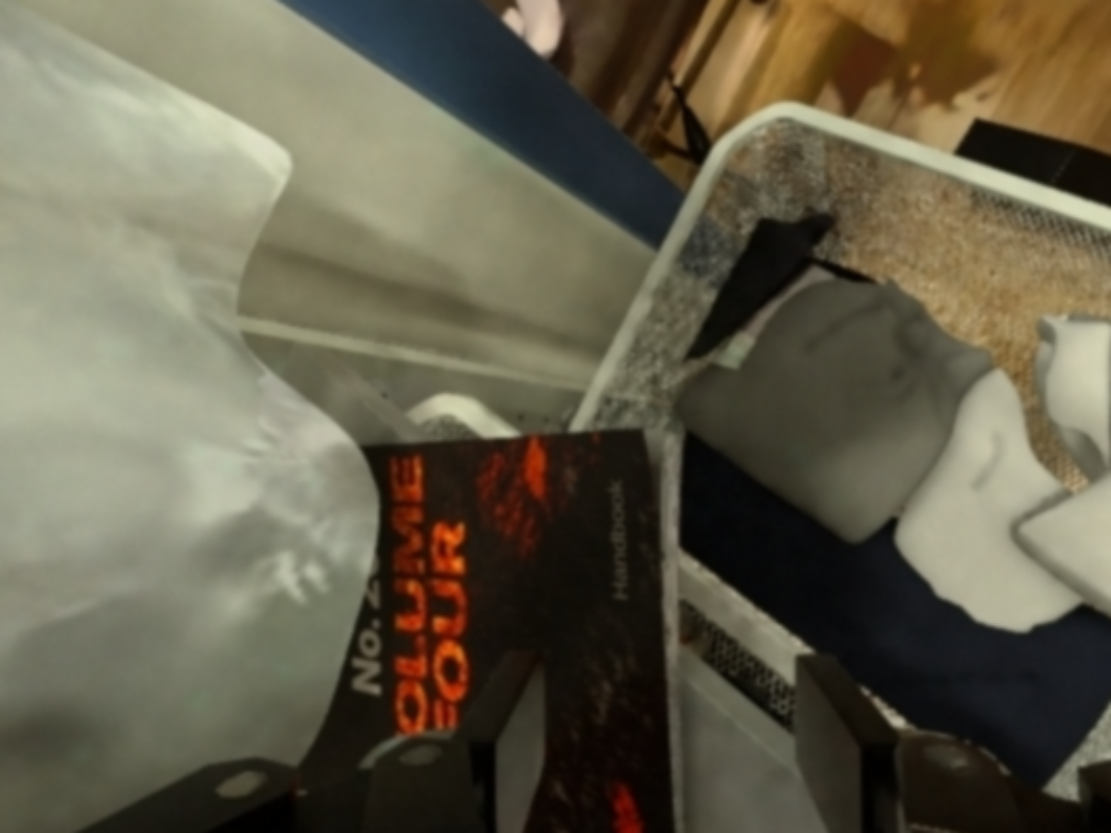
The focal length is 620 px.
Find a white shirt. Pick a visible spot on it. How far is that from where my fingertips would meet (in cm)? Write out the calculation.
Where the fingertips would meet: at (665, 697), depth ≈ 12.2 cm
White shirt: at (955, 530), depth ≈ 43.2 cm
Ahead = object depth - fingertip depth = 43.2 - 12.2 = 31.0 cm
Right of the fingertips ≈ 21.7 cm
Down from the fingertips ≈ 1.3 cm
Distance = √(ahead² + right² + down²) = √(31.0² + 21.7² + 1.3²) = 37.9 cm
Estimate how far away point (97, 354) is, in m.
0.161
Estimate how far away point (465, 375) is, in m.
0.382
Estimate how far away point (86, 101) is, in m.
0.157
